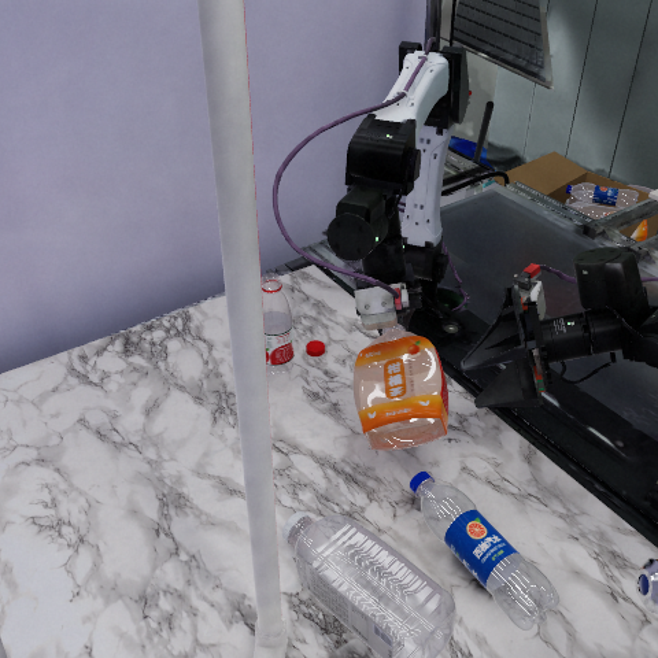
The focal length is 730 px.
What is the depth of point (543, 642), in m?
0.82
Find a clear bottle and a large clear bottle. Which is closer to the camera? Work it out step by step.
Clear bottle: pixel (490, 553), depth ≈ 84.0 cm
Large clear bottle: pixel (387, 599), depth ≈ 76.3 cm
Compare the depths: 76.3 < 84.0
Closer: large clear bottle
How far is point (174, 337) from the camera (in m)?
1.24
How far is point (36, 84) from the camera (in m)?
1.02
